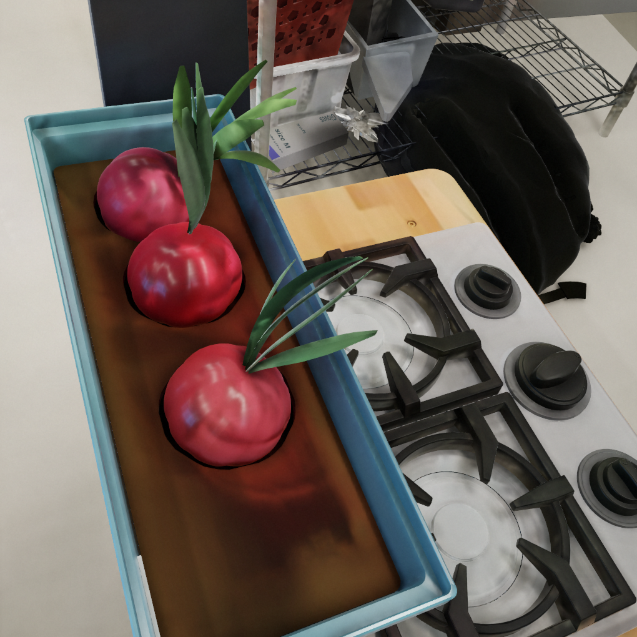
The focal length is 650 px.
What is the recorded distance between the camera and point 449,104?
130.4 centimetres

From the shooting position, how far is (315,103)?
1246 millimetres

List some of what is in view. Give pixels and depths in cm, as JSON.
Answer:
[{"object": "stove knob", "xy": [488, 290], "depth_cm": 46.3}, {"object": "red toy vegetable", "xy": [193, 266], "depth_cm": 26.9}]

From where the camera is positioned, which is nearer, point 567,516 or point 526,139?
point 567,516

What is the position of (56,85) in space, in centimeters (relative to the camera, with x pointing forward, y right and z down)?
(145.9, -58.4, -51.9)

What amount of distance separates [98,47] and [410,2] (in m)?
1.200

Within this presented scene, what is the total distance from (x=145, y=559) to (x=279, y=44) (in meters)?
1.041

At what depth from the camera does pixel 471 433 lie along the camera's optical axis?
0.395 m

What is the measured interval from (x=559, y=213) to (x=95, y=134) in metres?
1.060

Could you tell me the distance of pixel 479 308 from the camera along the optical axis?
0.469 meters

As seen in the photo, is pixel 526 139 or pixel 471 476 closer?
pixel 471 476

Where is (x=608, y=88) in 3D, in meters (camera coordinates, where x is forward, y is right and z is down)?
(1.517, 0.673, -0.532)

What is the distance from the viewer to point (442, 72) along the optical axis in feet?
4.650

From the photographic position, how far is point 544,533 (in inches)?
14.96

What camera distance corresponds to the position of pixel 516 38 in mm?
1774

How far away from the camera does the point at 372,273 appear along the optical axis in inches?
18.49

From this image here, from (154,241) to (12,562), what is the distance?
78.7 cm

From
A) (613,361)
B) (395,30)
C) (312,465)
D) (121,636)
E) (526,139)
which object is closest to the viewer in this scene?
(312,465)
